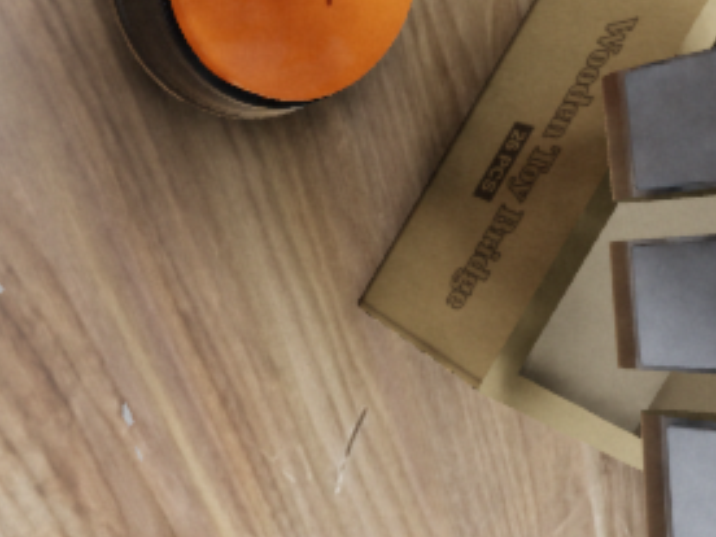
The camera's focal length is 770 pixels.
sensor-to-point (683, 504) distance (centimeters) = 17.0
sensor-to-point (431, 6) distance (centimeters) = 25.7
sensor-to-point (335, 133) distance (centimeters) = 25.3
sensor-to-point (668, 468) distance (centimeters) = 17.3
